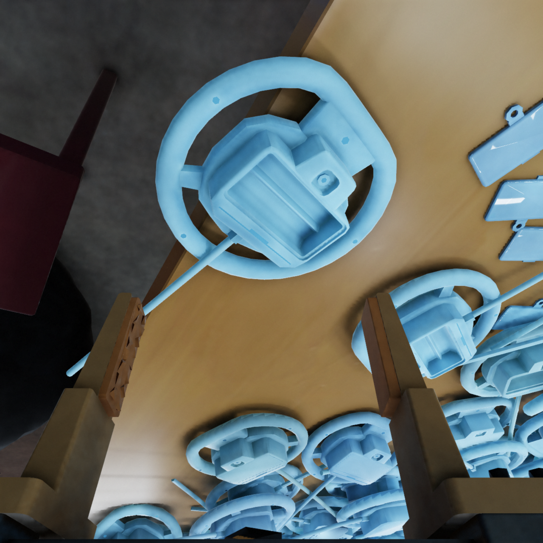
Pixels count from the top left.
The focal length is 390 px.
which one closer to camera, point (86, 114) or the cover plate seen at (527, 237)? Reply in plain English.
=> The cover plate seen at (527, 237) is in front.
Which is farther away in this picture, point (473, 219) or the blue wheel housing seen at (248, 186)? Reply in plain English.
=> My answer is point (473, 219).
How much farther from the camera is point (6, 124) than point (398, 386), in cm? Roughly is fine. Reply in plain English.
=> By about 74 centimetres.
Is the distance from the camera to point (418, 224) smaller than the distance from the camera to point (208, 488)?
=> yes
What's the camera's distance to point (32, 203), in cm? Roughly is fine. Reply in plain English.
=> The camera is 51 centimetres from point (32, 203).
